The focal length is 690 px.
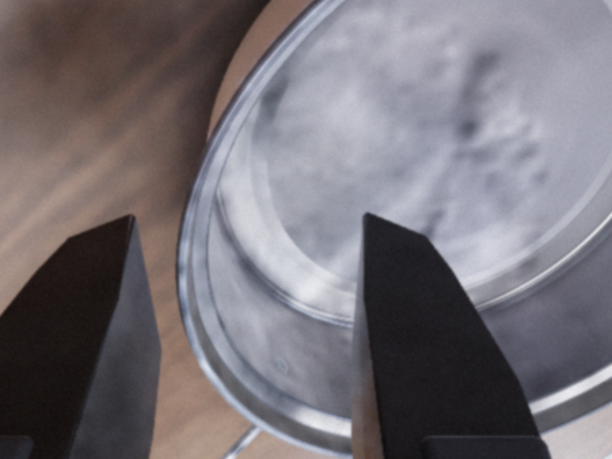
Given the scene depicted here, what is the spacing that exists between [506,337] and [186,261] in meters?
0.08

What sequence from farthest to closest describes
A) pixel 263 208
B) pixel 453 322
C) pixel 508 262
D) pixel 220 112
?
pixel 508 262
pixel 263 208
pixel 220 112
pixel 453 322

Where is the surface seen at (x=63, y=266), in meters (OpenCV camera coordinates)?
(-0.028, 0.004, 0.080)

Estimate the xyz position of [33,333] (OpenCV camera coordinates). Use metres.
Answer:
(-0.028, 0.011, 0.070)

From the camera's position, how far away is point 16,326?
71mm

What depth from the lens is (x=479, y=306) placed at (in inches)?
5.79

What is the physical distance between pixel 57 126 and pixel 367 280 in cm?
5.5

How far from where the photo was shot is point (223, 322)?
10.2cm

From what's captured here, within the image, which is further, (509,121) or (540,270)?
(540,270)

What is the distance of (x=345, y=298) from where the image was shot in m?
0.14

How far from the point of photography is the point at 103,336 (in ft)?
0.23

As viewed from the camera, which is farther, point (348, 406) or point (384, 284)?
point (348, 406)

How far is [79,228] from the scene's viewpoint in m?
0.12

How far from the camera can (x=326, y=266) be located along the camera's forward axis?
13.2 centimetres

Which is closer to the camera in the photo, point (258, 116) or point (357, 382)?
point (357, 382)

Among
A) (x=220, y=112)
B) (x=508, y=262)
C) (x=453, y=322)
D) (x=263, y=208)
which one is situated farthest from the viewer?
(x=508, y=262)

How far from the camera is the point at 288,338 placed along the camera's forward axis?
0.413ft

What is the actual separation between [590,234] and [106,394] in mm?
107

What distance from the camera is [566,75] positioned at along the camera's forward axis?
0.385 feet

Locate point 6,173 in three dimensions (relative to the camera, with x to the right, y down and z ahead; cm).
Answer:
(-4.6, -0.9, 10.6)

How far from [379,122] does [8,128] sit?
0.06m

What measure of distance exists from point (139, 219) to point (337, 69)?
0.04 m
